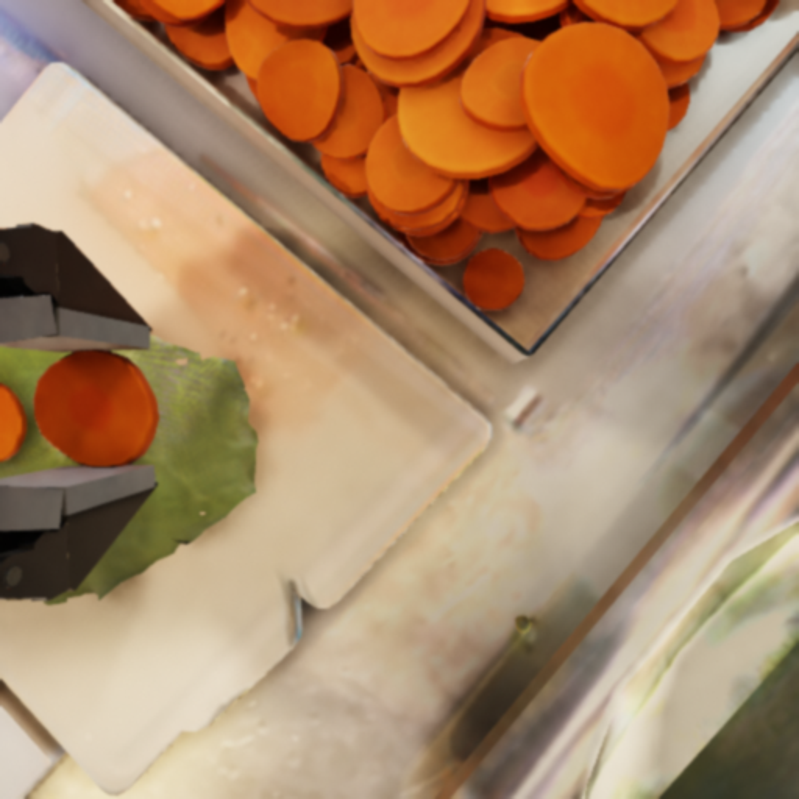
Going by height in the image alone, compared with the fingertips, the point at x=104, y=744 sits lower.
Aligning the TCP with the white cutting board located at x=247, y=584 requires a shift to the right.
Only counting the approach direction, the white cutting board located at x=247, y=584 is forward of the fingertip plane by 5.1cm.
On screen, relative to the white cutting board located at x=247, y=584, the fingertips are higher.
